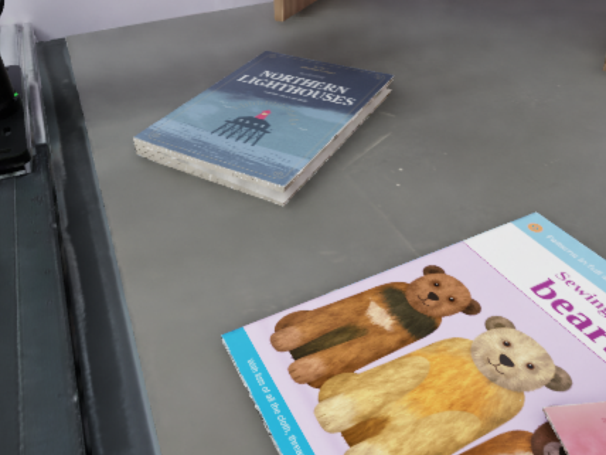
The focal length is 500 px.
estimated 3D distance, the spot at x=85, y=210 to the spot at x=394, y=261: 23.9 centimeters.
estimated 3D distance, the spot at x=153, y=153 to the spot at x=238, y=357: 21.7 centimeters.
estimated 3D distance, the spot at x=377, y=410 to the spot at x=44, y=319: 19.4 centimeters.
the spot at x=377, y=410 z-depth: 23.5 centimeters.
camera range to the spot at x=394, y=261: 32.2 centimeters.
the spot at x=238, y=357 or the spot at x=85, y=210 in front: The spot at x=238, y=357.
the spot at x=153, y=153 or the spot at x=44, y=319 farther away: The spot at x=153, y=153.
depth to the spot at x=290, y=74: 50.1 centimeters.
